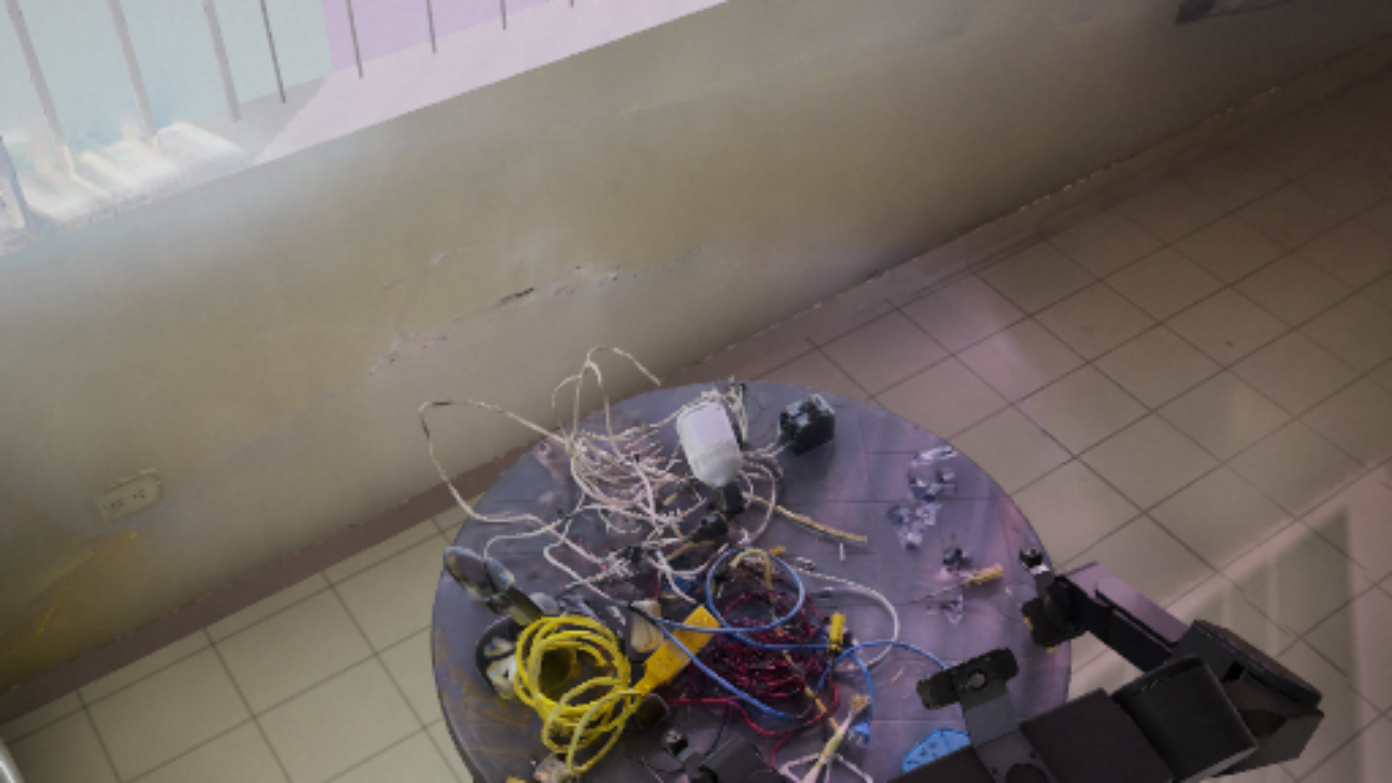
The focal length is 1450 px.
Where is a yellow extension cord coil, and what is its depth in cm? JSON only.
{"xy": [569, 719], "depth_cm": 199.5}
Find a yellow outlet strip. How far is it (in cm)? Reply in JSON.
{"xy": [659, 664], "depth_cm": 204.0}
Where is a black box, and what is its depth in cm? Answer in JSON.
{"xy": [797, 425], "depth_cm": 236.0}
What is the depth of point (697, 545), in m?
2.26
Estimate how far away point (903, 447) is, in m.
2.42
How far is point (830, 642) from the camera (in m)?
2.10
